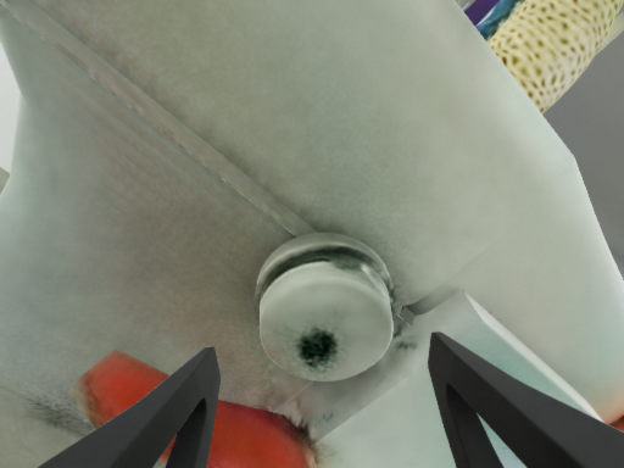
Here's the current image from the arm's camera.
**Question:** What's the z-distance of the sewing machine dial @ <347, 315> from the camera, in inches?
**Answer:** 4.5

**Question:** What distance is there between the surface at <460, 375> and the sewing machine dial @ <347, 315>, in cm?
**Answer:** 3.8

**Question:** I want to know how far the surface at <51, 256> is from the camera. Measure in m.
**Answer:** 0.134

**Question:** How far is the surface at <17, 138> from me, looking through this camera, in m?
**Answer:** 0.121

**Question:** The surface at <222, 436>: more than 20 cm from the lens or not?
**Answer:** No.

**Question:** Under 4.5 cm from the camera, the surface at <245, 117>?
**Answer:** No.

